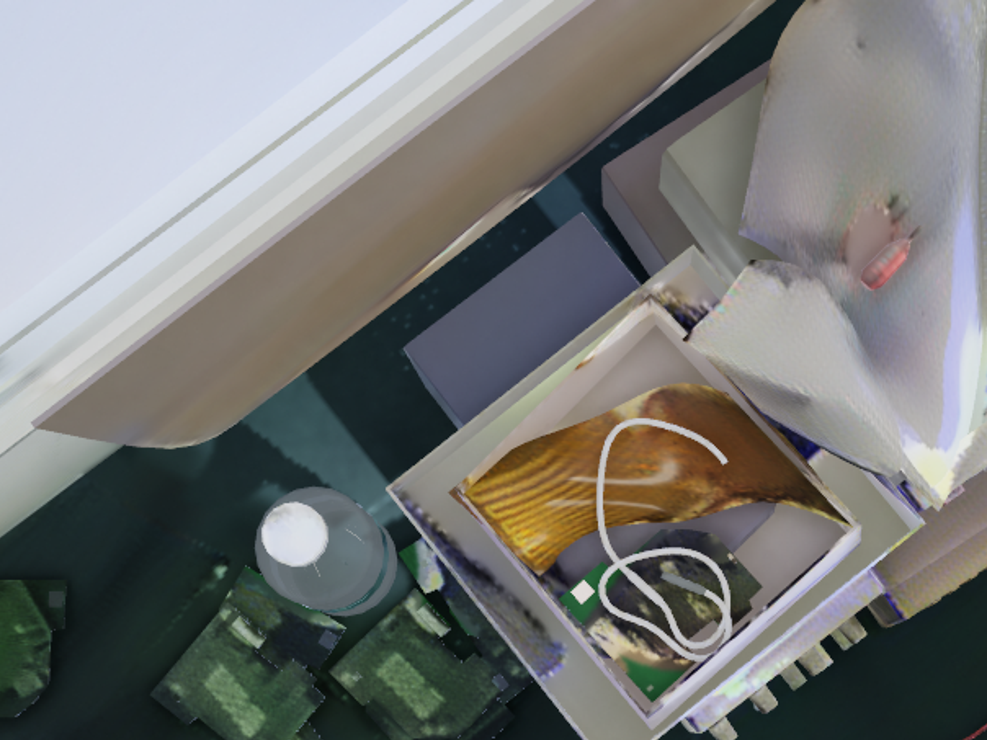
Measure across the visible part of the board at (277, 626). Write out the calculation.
Real span ~ 6.9 cm
Edges: (227, 595), (326, 657)
Span in the image = sqrt((326 - 227)**2 + (657 - 595)**2) = 117 px
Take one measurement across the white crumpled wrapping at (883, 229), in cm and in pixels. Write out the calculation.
Real span ~ 12.5 cm
Edges: (747, 187), (980, 260)
Span in the image = sqrt((980 - 747)**2 + (260 - 187)**2) = 244 px
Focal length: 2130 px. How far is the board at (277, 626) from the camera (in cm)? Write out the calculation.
Depth = focal length * real span / span in the image = 2130 * 6.9 / 117 = 125.6 cm
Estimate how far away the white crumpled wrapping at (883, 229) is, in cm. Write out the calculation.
Depth = focal length * real span / span in the image = 2130 * 12.5 / 244 = 109.1 cm
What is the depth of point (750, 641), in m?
1.091
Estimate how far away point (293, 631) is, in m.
1.246
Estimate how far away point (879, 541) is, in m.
1.101
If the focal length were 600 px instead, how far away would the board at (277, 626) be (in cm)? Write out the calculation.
Depth = focal length * real span / span in the image = 600 * 6.9 / 117 = 35.4 cm
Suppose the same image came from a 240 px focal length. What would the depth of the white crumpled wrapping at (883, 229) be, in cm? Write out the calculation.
Depth = focal length * real span / span in the image = 240 * 12.5 / 244 = 12.3 cm
